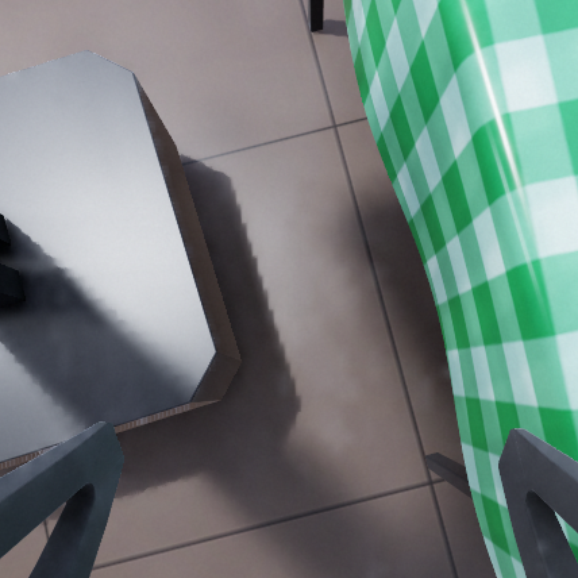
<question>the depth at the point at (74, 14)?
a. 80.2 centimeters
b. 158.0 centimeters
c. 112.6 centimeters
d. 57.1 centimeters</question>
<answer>c.</answer>
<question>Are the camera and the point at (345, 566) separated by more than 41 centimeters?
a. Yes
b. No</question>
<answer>a.</answer>
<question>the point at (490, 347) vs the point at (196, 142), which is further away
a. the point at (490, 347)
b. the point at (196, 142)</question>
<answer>b.</answer>
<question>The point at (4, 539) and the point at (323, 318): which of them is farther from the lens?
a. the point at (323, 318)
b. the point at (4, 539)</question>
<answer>a.</answer>
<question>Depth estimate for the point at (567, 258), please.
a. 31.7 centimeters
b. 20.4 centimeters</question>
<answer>b.</answer>
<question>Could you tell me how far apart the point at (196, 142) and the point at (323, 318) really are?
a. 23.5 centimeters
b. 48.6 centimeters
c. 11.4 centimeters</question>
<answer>b.</answer>
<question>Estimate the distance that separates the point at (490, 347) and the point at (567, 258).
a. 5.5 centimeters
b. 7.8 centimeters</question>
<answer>b.</answer>
